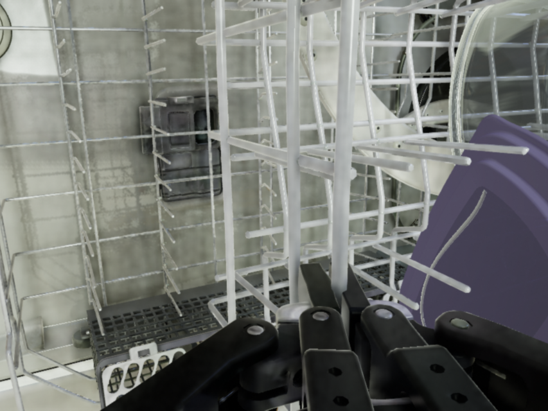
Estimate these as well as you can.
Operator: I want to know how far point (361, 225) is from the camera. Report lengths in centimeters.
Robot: 83.5 cm
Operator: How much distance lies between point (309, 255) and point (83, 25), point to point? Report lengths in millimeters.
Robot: 428 mm
